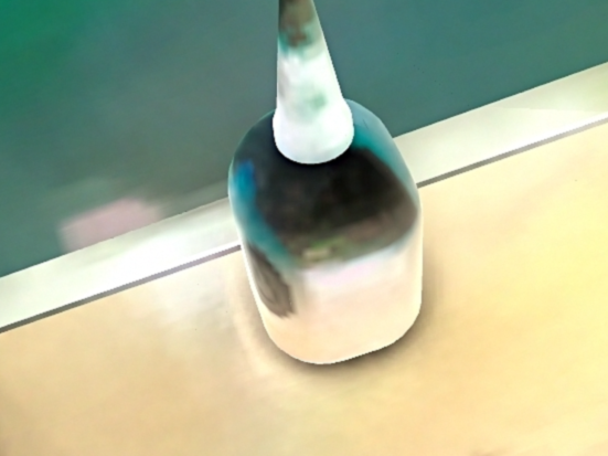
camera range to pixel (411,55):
395 mm
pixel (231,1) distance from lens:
429 mm
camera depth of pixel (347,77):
390 mm
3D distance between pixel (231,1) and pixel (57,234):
146 mm
